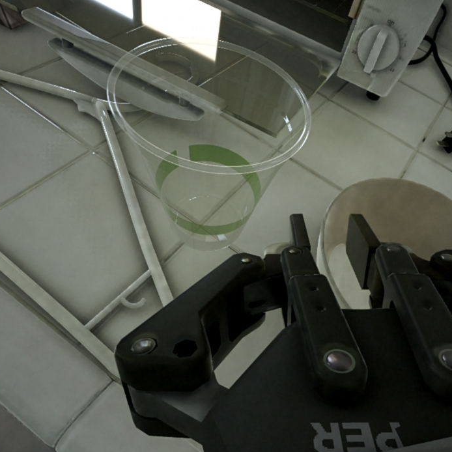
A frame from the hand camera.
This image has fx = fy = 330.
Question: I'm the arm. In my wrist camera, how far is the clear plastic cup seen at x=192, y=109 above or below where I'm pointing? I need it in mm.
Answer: 53 up

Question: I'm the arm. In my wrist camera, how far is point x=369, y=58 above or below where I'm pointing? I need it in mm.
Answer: 87 up

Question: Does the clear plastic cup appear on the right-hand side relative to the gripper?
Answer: no

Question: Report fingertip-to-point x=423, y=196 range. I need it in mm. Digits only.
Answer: 110

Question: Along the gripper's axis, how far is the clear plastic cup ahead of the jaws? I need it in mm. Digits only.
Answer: 68

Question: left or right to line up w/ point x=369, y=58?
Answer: right

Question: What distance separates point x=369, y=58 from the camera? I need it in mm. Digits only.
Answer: 312

